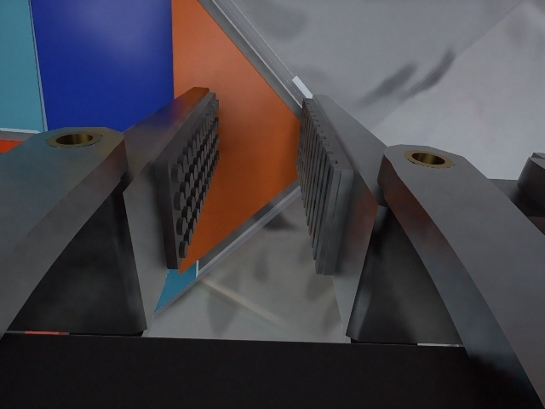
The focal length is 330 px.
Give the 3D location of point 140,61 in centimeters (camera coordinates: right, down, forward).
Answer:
(-4.2, -4.5, 10.5)

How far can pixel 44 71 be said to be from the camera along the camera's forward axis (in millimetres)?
106

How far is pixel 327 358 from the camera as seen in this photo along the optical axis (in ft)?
0.071

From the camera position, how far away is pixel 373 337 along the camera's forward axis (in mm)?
51

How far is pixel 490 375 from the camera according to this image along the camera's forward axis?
1.9 centimetres

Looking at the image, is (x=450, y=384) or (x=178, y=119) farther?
(x=178, y=119)

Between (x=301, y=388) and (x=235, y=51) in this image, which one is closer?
(x=301, y=388)

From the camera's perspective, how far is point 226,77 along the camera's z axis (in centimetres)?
10.3

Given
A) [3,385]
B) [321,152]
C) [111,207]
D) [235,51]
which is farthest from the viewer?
[235,51]

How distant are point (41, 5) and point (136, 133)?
8.0cm

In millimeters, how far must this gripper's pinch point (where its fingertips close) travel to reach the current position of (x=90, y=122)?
58

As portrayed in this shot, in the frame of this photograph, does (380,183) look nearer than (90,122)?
Yes

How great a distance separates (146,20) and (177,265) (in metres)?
0.082

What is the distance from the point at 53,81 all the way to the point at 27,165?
0.094 metres

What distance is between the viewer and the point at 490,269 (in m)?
0.023

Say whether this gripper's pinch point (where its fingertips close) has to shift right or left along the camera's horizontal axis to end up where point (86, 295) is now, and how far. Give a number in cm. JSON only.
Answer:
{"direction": "left", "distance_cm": 2.2}

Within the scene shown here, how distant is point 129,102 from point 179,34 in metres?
0.028

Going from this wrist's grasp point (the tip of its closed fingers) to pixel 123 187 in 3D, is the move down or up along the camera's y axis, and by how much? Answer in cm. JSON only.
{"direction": "down", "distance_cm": 2.0}

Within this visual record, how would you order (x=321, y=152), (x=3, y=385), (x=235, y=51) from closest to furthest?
(x=3, y=385) < (x=321, y=152) < (x=235, y=51)

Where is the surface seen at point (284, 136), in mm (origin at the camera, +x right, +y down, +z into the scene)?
(4, -23, 110)

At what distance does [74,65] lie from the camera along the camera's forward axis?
10.5 centimetres

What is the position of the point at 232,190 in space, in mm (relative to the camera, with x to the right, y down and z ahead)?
(-14, -5, 113)

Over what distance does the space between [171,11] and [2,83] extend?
61 mm

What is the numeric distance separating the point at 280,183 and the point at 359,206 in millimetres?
67

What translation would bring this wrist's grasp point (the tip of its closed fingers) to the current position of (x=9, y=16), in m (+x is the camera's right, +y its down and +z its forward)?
(-0.077, -0.036, 0.002)

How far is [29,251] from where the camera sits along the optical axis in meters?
0.024

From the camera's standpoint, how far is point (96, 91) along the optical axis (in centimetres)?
10.7
